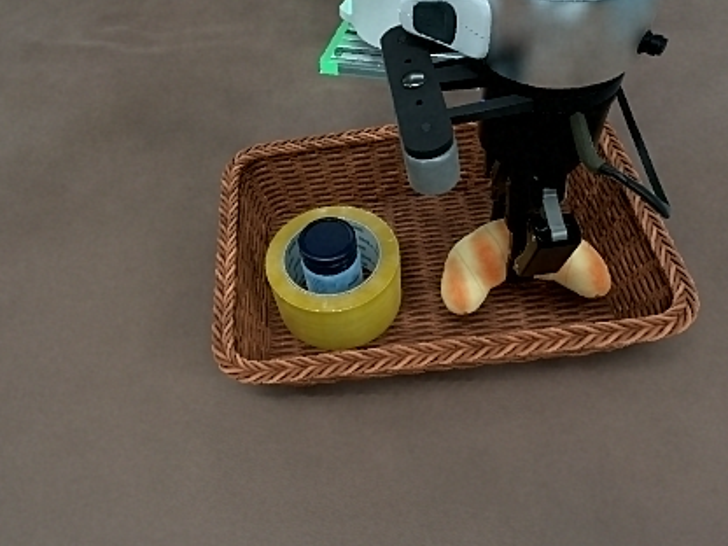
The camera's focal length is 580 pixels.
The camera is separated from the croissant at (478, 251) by 458 mm.
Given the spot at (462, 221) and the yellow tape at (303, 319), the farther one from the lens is the spot at (462, 221).
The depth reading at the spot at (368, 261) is 515 mm.
